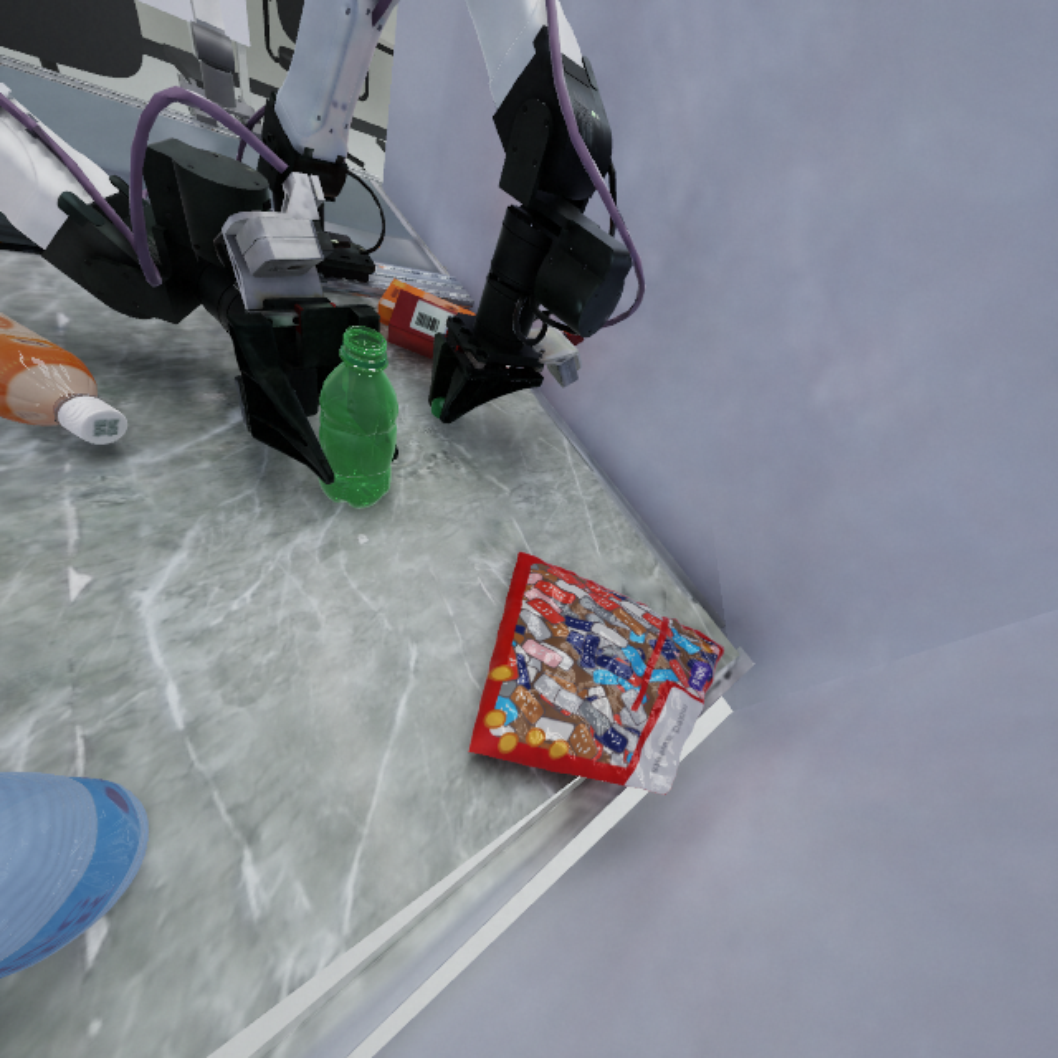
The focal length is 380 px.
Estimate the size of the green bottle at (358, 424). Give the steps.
Real size ≈ 15.0 cm
Edge pixels: (358, 326), (358, 508)
Size in the image = 508 - 326 = 182 px
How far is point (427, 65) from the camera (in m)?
0.691
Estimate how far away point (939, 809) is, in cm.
16.9
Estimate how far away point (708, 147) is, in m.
0.379
